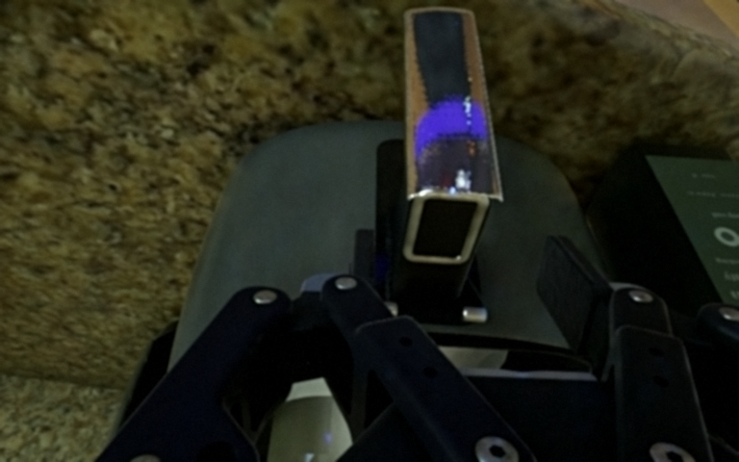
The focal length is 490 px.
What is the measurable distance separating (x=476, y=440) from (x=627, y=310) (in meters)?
0.062

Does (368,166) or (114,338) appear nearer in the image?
(368,166)

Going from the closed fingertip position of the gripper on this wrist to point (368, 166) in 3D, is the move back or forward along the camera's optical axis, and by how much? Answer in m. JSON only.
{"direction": "forward", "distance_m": 0.107}

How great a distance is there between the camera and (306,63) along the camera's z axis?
11.00 inches

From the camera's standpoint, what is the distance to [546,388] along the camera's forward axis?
91 mm

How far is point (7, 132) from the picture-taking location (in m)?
0.321

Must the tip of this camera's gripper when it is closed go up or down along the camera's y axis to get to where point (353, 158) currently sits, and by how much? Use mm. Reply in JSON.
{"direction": "up", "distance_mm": 49}

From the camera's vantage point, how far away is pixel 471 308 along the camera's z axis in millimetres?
214

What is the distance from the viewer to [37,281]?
450mm

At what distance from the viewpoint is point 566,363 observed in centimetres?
30.7

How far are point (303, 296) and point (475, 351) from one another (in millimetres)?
185

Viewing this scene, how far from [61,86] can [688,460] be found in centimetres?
34.3

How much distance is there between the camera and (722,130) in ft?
1.014

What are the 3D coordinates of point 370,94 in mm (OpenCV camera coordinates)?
(1, -82, 294)

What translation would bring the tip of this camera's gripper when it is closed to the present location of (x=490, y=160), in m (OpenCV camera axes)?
(0.014, -0.033, 0.010)

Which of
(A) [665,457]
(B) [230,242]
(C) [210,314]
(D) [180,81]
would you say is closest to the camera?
(A) [665,457]

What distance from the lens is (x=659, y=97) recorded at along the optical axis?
29.2cm

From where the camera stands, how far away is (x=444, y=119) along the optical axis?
187 mm

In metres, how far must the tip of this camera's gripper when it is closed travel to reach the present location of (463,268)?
0.035

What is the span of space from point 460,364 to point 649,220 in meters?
0.136

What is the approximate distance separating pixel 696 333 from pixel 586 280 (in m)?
0.027

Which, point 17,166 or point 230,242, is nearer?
point 230,242

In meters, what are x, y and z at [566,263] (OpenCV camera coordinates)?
(0.058, 0.009, 0.145)

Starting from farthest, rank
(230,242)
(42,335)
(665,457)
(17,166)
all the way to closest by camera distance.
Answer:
(42,335)
(17,166)
(230,242)
(665,457)

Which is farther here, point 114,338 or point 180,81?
point 114,338

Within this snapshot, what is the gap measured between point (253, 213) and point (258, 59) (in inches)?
3.47

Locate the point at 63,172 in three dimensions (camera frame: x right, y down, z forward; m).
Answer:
(-0.216, -0.041, 0.347)
